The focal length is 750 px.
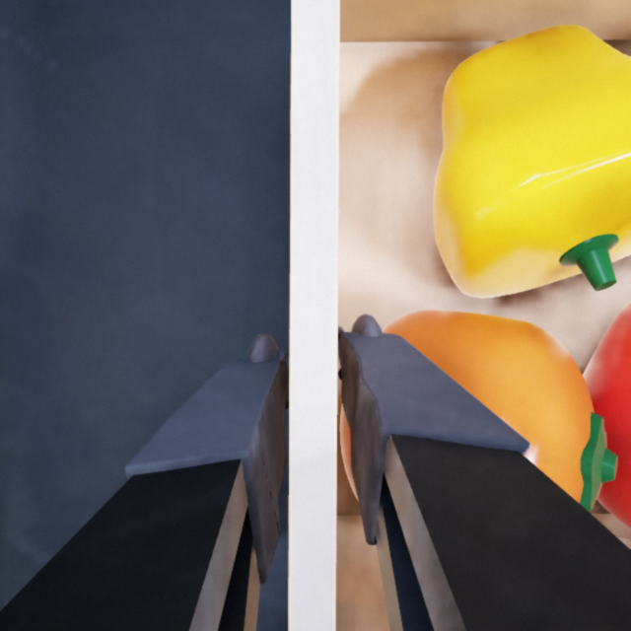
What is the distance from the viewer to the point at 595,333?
164mm

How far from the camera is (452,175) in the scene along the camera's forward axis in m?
0.124

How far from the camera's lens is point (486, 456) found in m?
0.075

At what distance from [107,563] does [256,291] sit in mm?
119

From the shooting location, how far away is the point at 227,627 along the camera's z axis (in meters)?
0.084

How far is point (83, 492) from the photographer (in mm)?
183

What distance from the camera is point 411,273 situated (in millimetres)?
163

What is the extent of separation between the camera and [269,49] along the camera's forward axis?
0.590 feet

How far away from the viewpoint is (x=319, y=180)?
0.080 meters

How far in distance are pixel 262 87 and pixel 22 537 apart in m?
0.125

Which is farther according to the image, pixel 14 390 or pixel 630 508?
pixel 14 390

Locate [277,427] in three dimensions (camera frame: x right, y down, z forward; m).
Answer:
(-0.005, 0.015, 0.098)

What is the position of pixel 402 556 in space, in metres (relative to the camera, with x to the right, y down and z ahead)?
(0.010, 0.028, 0.086)

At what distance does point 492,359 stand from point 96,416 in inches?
4.11

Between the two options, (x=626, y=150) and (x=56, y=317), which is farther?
(x=56, y=317)

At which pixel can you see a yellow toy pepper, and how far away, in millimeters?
(507, 142), 119 millimeters

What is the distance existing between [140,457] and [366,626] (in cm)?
5.1

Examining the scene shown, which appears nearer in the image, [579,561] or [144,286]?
[579,561]
